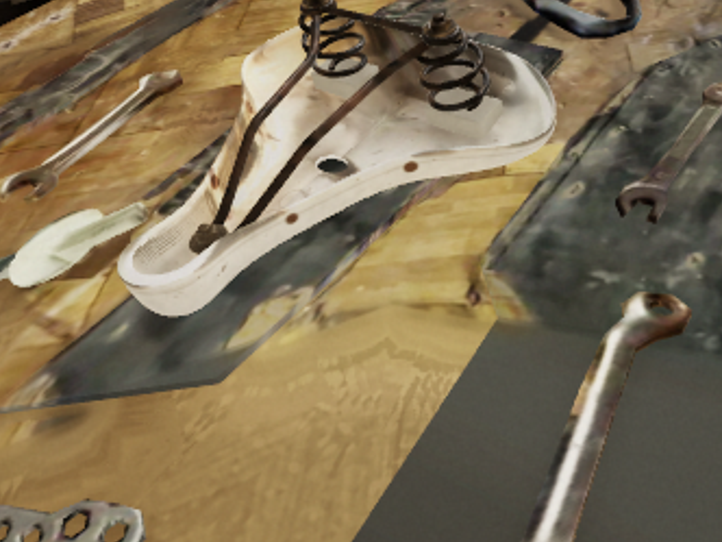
| sensor-to-spot at x=318, y=253 distance | 17.3 in. |
| sensor-to-white bicycle seat seen at x=301, y=103 distance | 21.2 in. |
| sensor-to-spot at x=444, y=75 distance | 19.9 in. |
| sensor-to-spot at x=327, y=75 distance | 20.3 in. |
| sensor-to-spot at x=701, y=249 distance | 15.2 in. |
| sensor-to-spot at x=551, y=416 distance | 13.5 in. |
